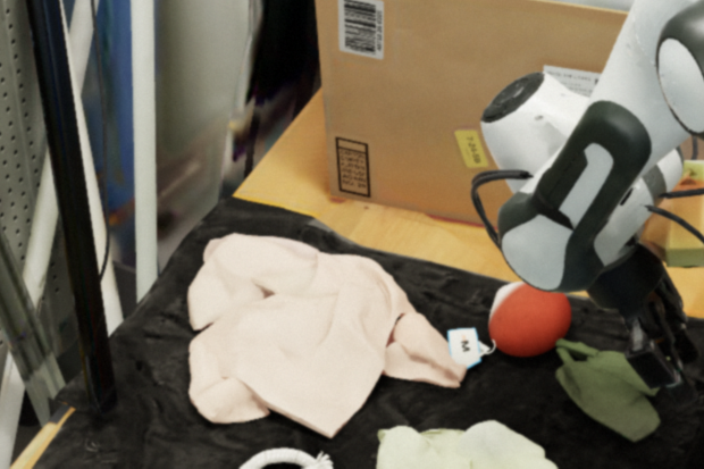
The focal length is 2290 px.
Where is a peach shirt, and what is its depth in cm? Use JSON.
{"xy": [278, 292], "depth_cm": 237.1}
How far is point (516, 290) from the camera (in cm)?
232.0
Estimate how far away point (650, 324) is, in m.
2.075
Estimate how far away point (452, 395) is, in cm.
229.3
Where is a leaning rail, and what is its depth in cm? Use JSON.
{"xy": [39, 367], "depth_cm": 305.7}
